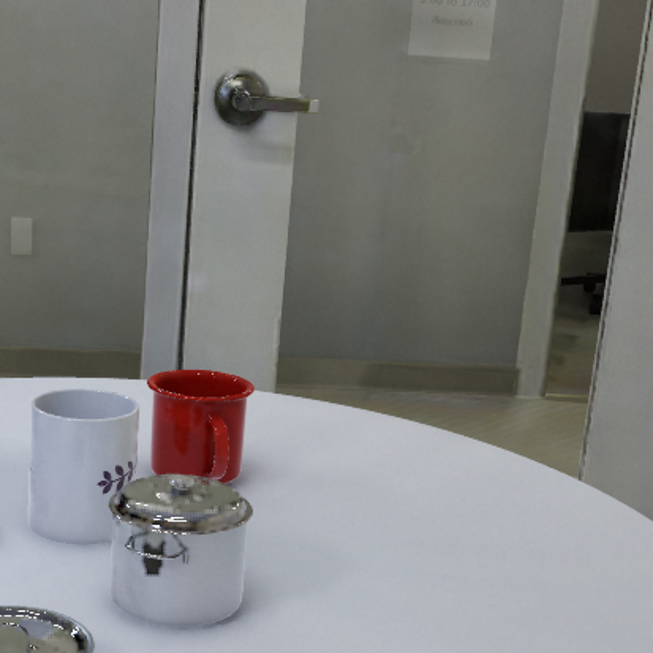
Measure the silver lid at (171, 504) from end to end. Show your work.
Physical size ~ 9.2 cm
Endpoints: (109, 504), (247, 504)
Size in the image = 247 - 109 = 138 px
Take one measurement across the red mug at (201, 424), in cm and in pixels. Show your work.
Physical size ~ 8.0 cm
Endpoints: (152, 417), (244, 430)
Size in the image = sqrt((244 - 152)**2 + (430 - 417)**2) = 93 px
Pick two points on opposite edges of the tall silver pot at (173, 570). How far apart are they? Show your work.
Physical size ~ 8.7 cm
Endpoints: (111, 569), (243, 572)
Size in the image = sqrt((243 - 111)**2 + (572 - 569)**2) = 132 px
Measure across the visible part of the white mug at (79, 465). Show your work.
Physical size ~ 8.0 cm
Endpoints: (28, 465), (135, 467)
Size in the image = sqrt((135 - 28)**2 + (467 - 465)**2) = 107 px
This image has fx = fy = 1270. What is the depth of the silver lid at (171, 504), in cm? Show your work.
Depth = focal length * physical size / size in the image = 1270 * 9.2 / 138 = 84.7 cm
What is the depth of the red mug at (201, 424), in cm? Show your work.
Depth = focal length * physical size / size in the image = 1270 * 8.0 / 93 = 109.2 cm
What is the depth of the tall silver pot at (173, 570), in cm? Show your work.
Depth = focal length * physical size / size in the image = 1270 * 8.7 / 132 = 83.7 cm
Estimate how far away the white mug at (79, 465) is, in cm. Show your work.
Depth = focal length * physical size / size in the image = 1270 * 8.0 / 107 = 95.0 cm
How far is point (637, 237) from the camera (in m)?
2.24
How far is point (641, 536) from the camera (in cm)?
102.8
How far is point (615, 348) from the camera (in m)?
2.29
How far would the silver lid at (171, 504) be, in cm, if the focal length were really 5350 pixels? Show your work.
Depth = focal length * physical size / size in the image = 5350 * 9.2 / 138 = 356.7 cm
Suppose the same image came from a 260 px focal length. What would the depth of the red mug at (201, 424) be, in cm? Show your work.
Depth = focal length * physical size / size in the image = 260 * 8.0 / 93 = 22.4 cm
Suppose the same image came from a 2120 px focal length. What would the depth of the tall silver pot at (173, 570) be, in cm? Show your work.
Depth = focal length * physical size / size in the image = 2120 * 8.7 / 132 = 139.7 cm
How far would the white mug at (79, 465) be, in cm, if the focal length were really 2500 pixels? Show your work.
Depth = focal length * physical size / size in the image = 2500 * 8.0 / 107 = 186.9 cm
